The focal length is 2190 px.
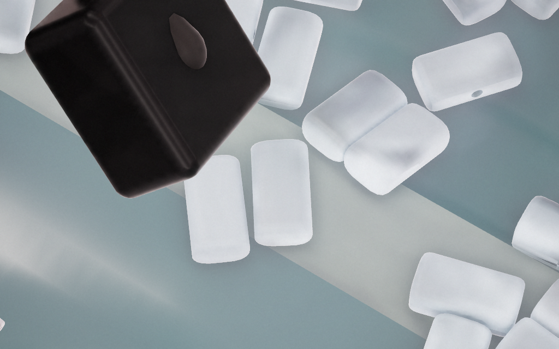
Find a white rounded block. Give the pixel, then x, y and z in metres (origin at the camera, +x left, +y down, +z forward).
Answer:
(473,76), at (-0.062, -0.032, 0.700)

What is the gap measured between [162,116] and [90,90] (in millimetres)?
16

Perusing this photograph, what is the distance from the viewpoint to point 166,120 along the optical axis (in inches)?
17.47

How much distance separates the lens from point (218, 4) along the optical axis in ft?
1.53

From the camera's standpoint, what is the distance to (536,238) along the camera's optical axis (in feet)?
2.20

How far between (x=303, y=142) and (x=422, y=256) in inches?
2.10

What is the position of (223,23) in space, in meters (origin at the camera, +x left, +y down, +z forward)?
(0.012, -0.032, 0.466)

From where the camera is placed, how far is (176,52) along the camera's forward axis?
451mm

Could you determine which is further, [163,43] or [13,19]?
[13,19]

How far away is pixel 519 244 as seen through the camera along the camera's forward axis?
0.68 meters

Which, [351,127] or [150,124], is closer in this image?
[150,124]

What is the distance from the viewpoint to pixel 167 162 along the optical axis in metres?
0.45

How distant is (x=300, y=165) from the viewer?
67.7 centimetres

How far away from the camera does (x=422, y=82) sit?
701 millimetres

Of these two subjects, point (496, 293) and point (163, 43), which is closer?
point (163, 43)

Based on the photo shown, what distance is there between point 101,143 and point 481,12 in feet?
0.95

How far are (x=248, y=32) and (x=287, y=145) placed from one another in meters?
0.05

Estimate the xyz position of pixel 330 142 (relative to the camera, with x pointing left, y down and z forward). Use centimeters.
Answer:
(-1.6, -1.0, 68.3)
